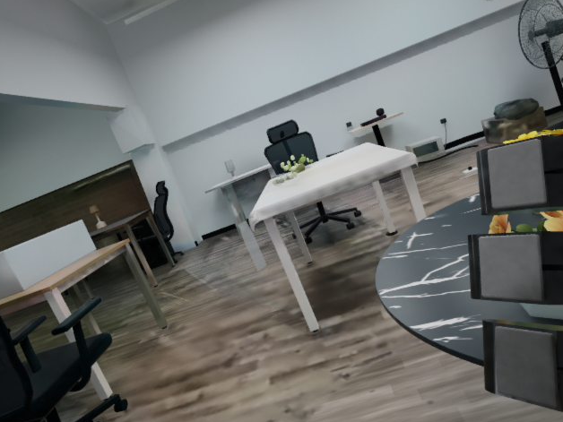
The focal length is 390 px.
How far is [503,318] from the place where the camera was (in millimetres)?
527

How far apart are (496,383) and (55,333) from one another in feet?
5.677

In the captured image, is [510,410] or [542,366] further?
[510,410]

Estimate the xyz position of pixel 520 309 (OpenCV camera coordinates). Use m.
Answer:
(0.326, 0.135, 0.532)

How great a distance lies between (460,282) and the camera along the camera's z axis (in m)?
0.655

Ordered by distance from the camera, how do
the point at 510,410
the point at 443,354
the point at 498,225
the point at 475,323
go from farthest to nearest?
the point at 443,354 > the point at 510,410 > the point at 475,323 > the point at 498,225

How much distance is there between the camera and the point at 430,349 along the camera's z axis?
1.629m

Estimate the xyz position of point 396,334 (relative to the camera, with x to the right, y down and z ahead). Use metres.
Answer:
(0.539, 0.578, 1.819)

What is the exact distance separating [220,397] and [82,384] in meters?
0.615

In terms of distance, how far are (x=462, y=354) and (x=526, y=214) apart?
464 mm

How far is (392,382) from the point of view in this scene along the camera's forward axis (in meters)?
1.532

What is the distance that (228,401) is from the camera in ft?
5.924

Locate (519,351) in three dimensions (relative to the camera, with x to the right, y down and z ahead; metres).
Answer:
(0.093, 0.055, 0.153)

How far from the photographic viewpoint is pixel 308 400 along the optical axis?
1.612 metres

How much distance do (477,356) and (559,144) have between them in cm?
40.5

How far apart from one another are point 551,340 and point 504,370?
0.073ft

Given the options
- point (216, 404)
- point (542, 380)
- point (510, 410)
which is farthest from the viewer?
point (216, 404)

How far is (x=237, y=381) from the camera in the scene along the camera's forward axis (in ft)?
6.370

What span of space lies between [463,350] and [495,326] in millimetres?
385

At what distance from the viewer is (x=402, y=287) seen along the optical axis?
2.343 ft

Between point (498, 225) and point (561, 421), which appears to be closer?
point (498, 225)

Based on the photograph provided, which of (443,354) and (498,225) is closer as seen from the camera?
(498,225)

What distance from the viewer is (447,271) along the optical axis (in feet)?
2.328
